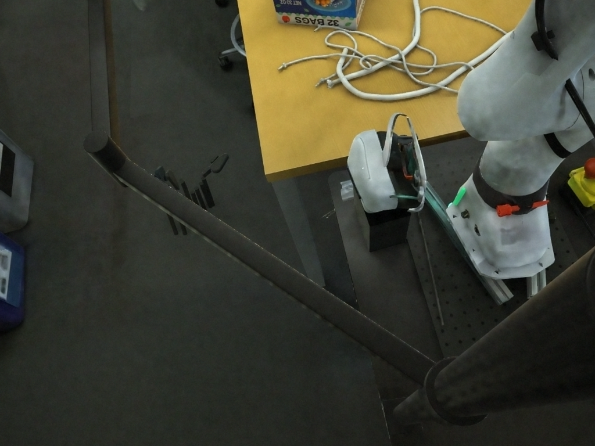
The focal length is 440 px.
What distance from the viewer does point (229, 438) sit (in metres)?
1.75

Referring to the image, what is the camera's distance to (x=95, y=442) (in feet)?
5.94

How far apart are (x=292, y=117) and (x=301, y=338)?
3.481 feet

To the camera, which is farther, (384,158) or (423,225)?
(423,225)

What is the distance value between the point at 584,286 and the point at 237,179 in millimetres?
2215

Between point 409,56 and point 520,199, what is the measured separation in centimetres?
60.5

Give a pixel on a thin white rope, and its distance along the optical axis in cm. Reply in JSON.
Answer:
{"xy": [365, 61], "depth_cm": 116.0}

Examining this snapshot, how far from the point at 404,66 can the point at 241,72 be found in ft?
5.39

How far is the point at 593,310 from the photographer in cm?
8.9

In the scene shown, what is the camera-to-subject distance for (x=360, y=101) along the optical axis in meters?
1.13

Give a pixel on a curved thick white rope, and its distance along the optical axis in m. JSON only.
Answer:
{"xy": [356, 93], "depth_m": 1.129}

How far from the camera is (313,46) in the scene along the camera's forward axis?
1237 millimetres

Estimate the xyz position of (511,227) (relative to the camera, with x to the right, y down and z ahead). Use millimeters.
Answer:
(371, 8, 761)

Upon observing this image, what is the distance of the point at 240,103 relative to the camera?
248.2 cm

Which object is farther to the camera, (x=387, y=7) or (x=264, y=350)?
(x=264, y=350)

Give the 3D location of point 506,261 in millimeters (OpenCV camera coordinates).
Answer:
(378, 70, 793)

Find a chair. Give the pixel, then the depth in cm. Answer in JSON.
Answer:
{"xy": [223, 54], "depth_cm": 252.5}

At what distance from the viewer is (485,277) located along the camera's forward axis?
33.32 inches

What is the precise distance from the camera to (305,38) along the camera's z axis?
1254 mm
